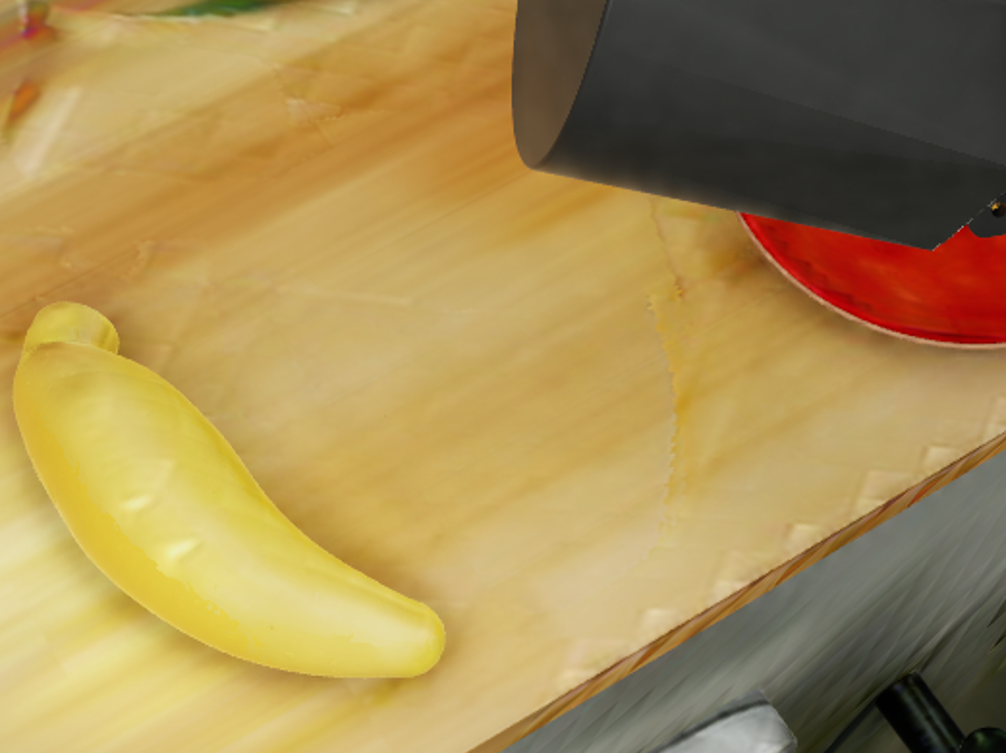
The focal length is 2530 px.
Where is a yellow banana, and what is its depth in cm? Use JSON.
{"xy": [236, 547], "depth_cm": 43.3}
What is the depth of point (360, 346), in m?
0.483
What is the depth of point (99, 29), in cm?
51.1
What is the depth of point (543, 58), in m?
0.275
